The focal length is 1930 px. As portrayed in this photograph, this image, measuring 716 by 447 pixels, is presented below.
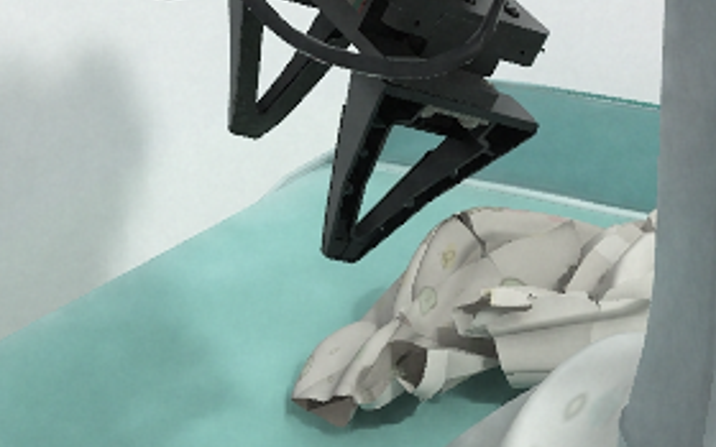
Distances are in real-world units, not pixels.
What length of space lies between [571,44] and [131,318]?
646 millimetres

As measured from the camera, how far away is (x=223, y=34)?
1150 millimetres

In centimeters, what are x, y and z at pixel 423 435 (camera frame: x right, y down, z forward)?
(2.8, 9.2, 84.0)

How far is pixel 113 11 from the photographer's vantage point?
1.065m

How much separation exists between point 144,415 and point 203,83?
32.5 cm

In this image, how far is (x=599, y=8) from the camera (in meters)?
1.538

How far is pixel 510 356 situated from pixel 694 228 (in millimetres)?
415

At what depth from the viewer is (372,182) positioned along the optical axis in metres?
1.112

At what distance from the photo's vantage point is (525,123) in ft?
2.121

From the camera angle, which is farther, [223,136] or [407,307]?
[223,136]

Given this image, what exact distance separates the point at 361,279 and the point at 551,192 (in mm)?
160

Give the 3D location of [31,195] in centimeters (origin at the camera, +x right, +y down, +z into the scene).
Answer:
(-17.6, -1.5, 104.0)

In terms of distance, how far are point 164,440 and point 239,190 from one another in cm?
36.8

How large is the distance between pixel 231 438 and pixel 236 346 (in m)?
0.089

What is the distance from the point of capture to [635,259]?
85.3cm

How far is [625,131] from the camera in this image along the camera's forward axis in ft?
3.886

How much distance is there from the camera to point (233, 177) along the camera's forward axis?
118.6cm

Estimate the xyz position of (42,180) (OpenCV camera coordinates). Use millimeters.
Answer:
(-172, -24, 1044)

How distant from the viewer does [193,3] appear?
1.121m

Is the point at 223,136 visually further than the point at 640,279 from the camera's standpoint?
Yes
